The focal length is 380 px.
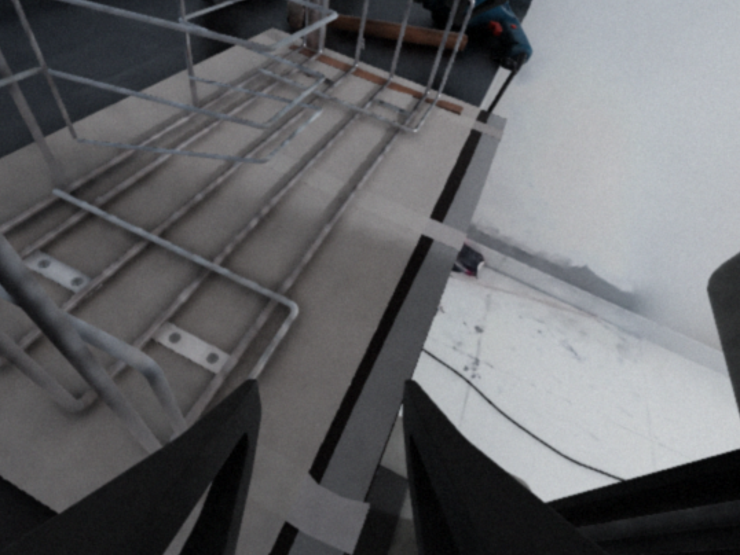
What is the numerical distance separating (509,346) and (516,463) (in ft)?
1.29

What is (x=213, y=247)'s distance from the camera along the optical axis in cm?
26.5

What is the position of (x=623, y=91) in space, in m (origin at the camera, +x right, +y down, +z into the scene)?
(0.667, -0.493, 1.032)

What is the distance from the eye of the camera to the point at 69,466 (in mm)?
170

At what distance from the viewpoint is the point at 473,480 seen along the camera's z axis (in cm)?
6.6

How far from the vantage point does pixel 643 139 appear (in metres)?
1.09

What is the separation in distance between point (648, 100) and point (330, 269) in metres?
1.16

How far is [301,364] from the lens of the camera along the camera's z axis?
226 millimetres

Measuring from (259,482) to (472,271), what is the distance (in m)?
1.44

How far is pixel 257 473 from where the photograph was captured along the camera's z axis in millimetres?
186

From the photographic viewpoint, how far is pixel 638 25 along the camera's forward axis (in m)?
0.93

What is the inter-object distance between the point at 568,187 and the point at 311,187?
1177 mm

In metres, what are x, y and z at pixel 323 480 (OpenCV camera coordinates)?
(-0.024, 0.102, 0.191)

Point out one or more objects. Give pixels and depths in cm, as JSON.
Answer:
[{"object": "wire rack", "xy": [105, 236], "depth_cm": 25.0}]

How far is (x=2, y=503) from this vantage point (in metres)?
0.17

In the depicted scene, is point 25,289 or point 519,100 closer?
point 25,289

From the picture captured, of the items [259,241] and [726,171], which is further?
[726,171]

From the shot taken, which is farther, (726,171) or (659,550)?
(726,171)
